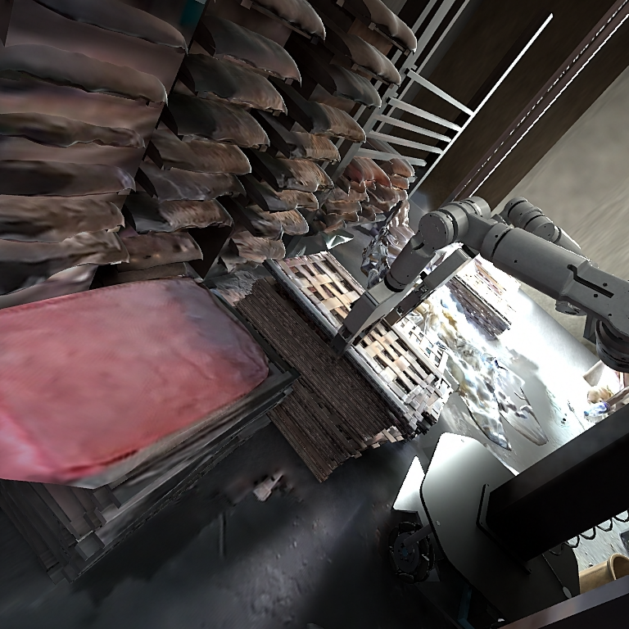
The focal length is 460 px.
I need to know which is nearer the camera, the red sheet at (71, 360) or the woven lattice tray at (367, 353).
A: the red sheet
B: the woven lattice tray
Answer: A
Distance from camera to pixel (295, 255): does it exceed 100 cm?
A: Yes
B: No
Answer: A
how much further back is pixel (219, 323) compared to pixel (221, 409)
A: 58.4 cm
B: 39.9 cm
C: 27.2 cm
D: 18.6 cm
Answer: D
